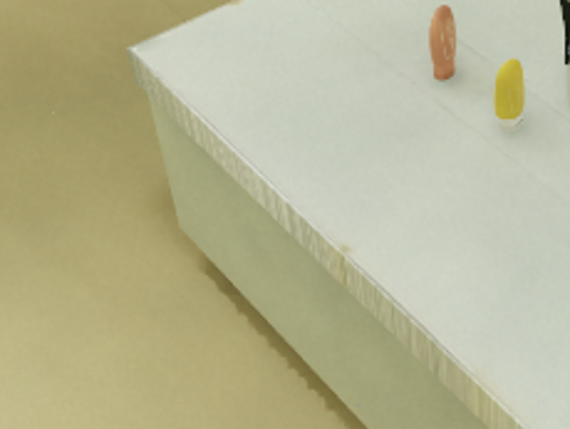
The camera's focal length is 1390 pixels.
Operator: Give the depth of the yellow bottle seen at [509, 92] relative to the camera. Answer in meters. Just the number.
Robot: 1.63
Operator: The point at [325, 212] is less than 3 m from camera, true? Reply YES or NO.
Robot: YES
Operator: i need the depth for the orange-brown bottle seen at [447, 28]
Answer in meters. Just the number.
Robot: 1.72
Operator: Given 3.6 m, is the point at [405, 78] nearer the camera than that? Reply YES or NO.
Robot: YES
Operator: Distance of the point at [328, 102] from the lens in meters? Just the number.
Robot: 1.76
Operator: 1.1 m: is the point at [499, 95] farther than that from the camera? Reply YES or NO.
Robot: YES
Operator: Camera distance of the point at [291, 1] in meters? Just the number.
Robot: 1.93
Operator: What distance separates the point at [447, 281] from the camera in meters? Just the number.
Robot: 1.51
